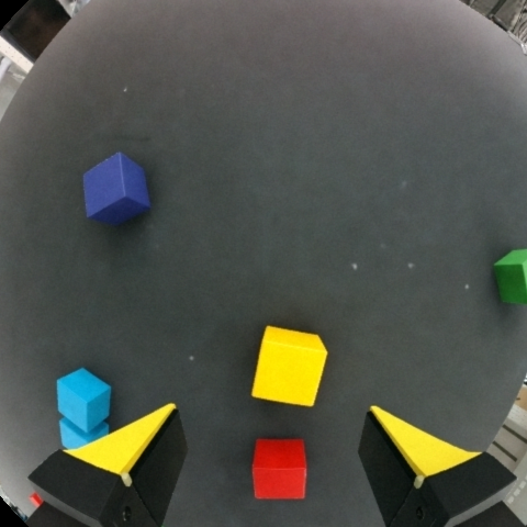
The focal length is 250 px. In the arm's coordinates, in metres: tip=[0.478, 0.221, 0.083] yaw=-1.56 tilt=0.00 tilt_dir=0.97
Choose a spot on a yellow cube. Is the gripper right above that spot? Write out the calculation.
Yellow cube: at (283, 372)
Spot straight below the gripper: (279, 384)
Offset right in the picture ≈ 0.002 m
Offset up in the picture ≈ 0.006 m
Picture right, in the arm's axes = (cos(yaw), sin(yaw)) = (cos(-1.56), sin(-1.56)) = (0.011, -1.000)
Picture up, in the arm's axes = (-sin(yaw), cos(yaw)) = (1.000, 0.011)
Move = offset right × picture right + offset up × picture up = 0.002 × (0.011, -1.000) + 0.006 × (1.000, 0.011) = (0.006, -0.002) m
New position = tip + move = (0.478, 0.221) + (0.006, -0.002) = (0.484, 0.219) m
Distance to move = √(0.006² + (-0.002)²) = 0.006 m
Lined up (within 0.02 m)? 0.006 < 0.02, so yes
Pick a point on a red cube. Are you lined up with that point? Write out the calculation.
Red cube: at (286, 463)
Spot straight below the gripper: (279, 384)
Offset right in the picture ≈ 0.003 m
Offset up in the picture ≈ -0.057 m
Picture right, in the arm's axes = (cos(yaw), sin(yaw)) = (cos(-1.56), sin(-1.56)) = (0.011, -1.000)
Picture up, in the arm's axes = (-sin(yaw), cos(yaw)) = (1.000, 0.011)
Move = offset right × picture right + offset up × picture up = 0.003 × (0.011, -1.000) + (-0.057) × (1.000, 0.011) = (-0.057, -0.004) m
New position = tip + move = (0.478, 0.221) + (-0.057, -0.004) = (0.421, 0.217) m
Distance to move = √((-0.057)² + (-0.004)²) = 0.057 m
Lined up (within 0.02 m)? 0.057 ≥ 0.02, so no
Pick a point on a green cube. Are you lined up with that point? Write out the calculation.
Green cube: at (525, 283)
Spot straight below the gripper: (279, 384)
Offset right in the picture ≈ 0.159 m
Offset up in the picture ≈ 0.043 m
Picture right, in the arm's axes = (cos(yaw), sin(yaw)) = (cos(-1.56), sin(-1.56)) = (0.011, -1.000)
Picture up, in the arm's axes = (-sin(yaw), cos(yaw)) = (1.000, 0.011)
Move = offset right × picture right + offset up × picture up = 0.159 × (0.011, -1.000) + 0.043 × (1.000, 0.011) = (0.045, -0.159) m
New position = tip + move = (0.478, 0.221) + (0.045, -0.159) = (0.523, 0.062) m
Distance to move = √(0.045² + (-0.159)²) = 0.165 m
Lined up (within 0.02 m)? 0.165 ≥ 0.02, so no
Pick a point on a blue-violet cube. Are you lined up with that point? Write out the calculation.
Blue-violet cube: at (116, 180)
Spot straight below the gripper: (279, 384)
Offset right in the picture ≈ -0.088 m
Offset up in the picture ≈ 0.101 m
Picture right, in the arm's axes = (cos(yaw), sin(yaw)) = (cos(-1.56), sin(-1.56)) = (0.011, -1.000)
Picture up, in the arm's axes = (-sin(yaw), cos(yaw)) = (1.000, 0.011)
Move = offset right × picture right + offset up × picture up = -0.088 × (0.011, -1.000) + 0.101 × (1.000, 0.011) = (0.100, 0.089) m
New position = tip + move = (0.478, 0.221) + (0.100, 0.089) = (0.578, 0.310) m
Distance to move = √(0.100² + 0.089²) = 0.134 m
Lined up (within 0.02 m)? 0.134 ≥ 0.02, so no
